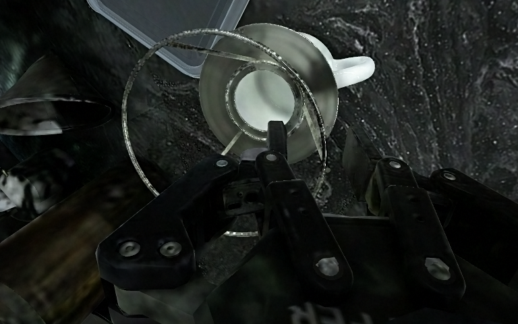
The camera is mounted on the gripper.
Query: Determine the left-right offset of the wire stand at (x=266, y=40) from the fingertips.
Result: 2.3 centimeters left
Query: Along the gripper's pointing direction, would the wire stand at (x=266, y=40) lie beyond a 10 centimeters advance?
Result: no
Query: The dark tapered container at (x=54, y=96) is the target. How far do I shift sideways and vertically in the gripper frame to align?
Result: 22.0 centimeters left, 2.6 centimeters down
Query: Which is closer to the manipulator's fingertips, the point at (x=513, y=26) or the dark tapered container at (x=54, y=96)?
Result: the point at (x=513, y=26)
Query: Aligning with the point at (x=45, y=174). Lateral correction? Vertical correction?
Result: 29.2 centimeters left, 14.1 centimeters down
